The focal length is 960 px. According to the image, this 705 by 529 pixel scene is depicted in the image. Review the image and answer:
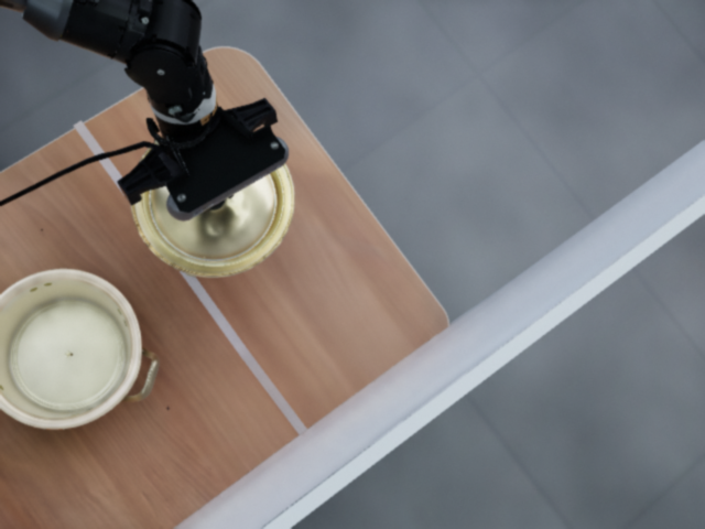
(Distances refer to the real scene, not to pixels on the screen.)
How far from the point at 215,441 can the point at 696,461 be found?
122.4 centimetres

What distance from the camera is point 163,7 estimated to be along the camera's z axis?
771mm

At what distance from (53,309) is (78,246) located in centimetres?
7.7

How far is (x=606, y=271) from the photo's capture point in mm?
344

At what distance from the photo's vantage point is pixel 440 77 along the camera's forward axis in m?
2.017

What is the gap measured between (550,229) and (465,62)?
398 millimetres

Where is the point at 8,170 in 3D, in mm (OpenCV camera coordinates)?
(-393, -107, 1095)

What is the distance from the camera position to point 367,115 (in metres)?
1.974

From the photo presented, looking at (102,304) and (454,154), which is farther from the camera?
(454,154)

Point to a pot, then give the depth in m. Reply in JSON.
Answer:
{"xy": [61, 379], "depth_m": 1.054}

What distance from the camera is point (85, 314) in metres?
1.073

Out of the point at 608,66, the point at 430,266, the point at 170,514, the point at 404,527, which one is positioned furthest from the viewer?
the point at 608,66

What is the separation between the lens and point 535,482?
73.60 inches

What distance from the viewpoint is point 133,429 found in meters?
1.057

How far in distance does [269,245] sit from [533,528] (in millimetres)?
1093

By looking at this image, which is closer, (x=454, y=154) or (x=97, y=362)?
(x=97, y=362)

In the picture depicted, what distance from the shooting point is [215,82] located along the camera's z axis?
1156 mm

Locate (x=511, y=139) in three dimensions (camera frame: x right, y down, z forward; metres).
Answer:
(0.334, -0.262, 2.014)
